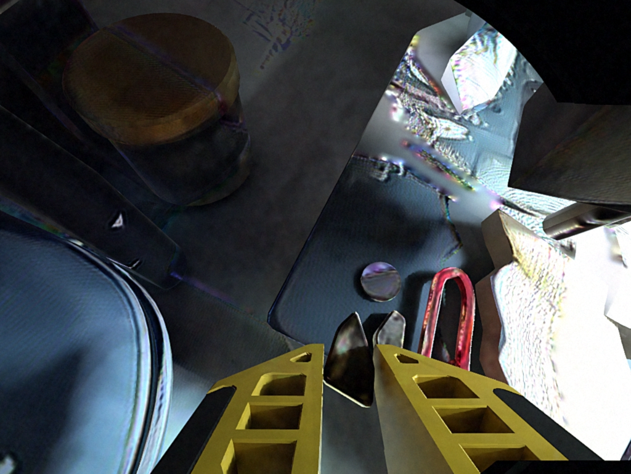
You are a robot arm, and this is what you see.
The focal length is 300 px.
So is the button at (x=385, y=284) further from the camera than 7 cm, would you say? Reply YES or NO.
YES.
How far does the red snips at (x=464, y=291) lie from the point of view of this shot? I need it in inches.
Approx. 5.8 in.
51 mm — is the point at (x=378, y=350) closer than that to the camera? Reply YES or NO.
NO.
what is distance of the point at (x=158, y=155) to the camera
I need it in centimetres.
Approx. 22.6 cm.
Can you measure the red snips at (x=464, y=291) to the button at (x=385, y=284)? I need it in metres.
Approx. 0.038 m.
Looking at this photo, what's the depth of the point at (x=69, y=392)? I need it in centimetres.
Approx. 15.0 cm.
